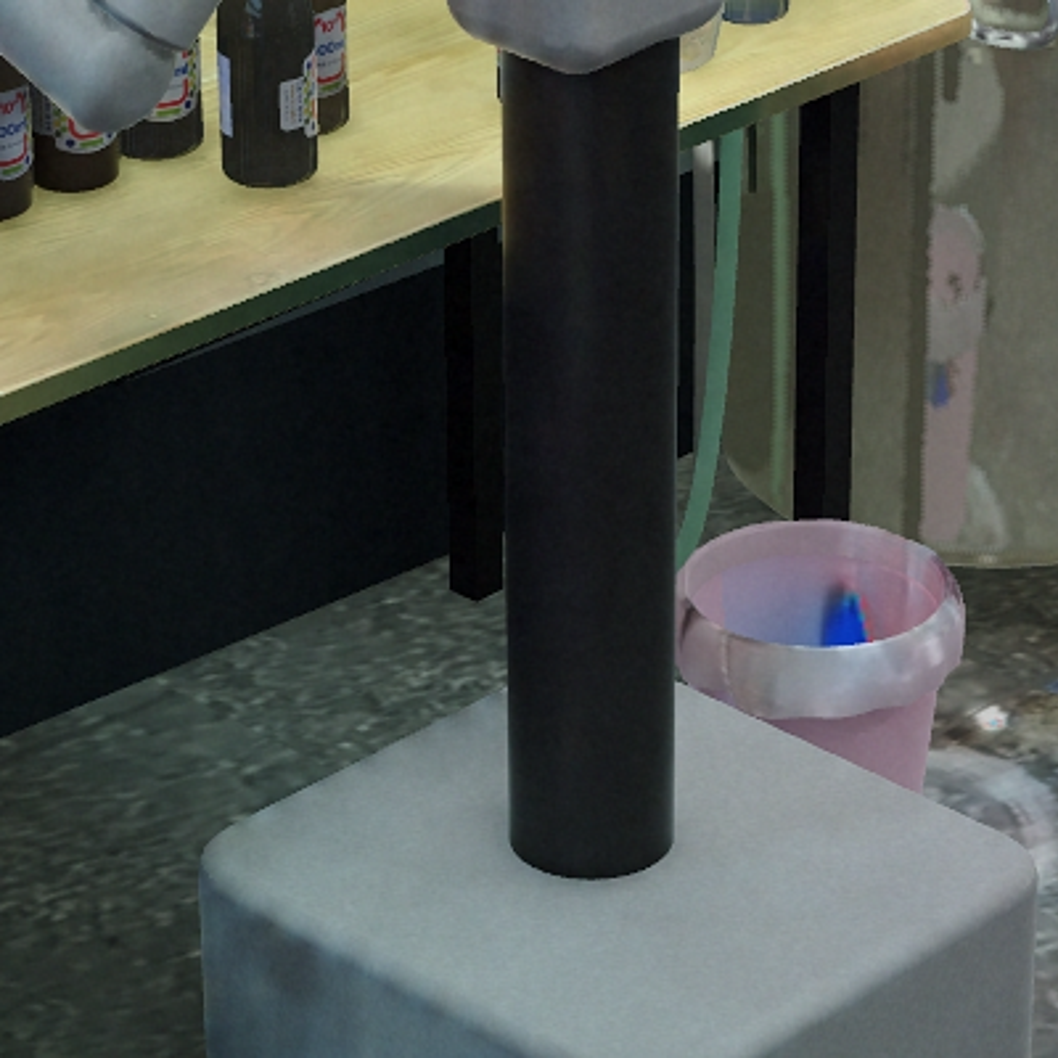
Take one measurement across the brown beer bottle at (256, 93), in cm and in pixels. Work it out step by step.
Actual size ≈ 7.4 cm
Edge pixels: (220, 93), (316, 93)
Size in the image = 316 − 220 = 96 px
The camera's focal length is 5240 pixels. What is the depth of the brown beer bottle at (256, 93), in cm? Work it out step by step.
Distance from the camera = focal length × actual size / size in the image = 5240 × 7.4 / 96 = 403.9 cm
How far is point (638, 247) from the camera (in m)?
3.82
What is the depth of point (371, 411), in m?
4.95
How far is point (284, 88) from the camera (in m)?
4.03
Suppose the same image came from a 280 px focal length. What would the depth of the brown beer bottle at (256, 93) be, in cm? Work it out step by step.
Distance from the camera = focal length × actual size / size in the image = 280 × 7.4 / 96 = 21.6 cm
